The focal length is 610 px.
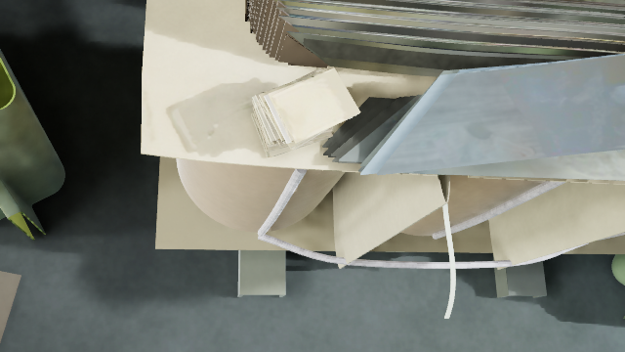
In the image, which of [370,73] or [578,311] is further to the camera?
[578,311]

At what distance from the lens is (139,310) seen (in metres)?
0.99

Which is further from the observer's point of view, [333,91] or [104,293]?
[104,293]

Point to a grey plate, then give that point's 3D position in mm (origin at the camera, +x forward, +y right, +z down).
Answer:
(386,139), at (508, 61, -30)

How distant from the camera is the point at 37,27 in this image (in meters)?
1.10

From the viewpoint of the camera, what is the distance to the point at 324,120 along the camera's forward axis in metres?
0.46

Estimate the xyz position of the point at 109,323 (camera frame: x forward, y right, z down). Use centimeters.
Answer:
(98.1, -32.4, 23.5)

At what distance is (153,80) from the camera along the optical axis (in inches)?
19.86

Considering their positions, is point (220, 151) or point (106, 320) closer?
point (220, 151)

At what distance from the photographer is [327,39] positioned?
0.50 m

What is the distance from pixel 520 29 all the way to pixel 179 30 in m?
0.28

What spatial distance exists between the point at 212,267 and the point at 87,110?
352 mm

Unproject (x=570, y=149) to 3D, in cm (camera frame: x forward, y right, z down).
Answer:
(48.7, 20.5, -2.1)

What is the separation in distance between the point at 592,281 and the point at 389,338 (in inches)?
16.53

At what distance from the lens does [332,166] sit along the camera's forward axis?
20.43 inches

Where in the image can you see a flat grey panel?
(543, 110)

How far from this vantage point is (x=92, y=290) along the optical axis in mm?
990

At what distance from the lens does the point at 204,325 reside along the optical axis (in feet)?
3.31

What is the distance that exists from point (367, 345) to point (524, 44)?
669mm
